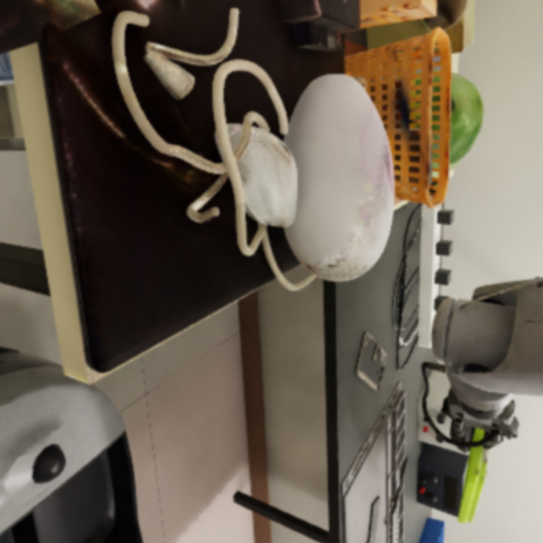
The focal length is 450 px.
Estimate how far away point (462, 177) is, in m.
1.134
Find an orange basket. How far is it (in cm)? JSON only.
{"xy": [406, 71], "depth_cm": 41.7}
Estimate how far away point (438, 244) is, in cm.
92.3
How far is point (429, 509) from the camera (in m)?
1.294
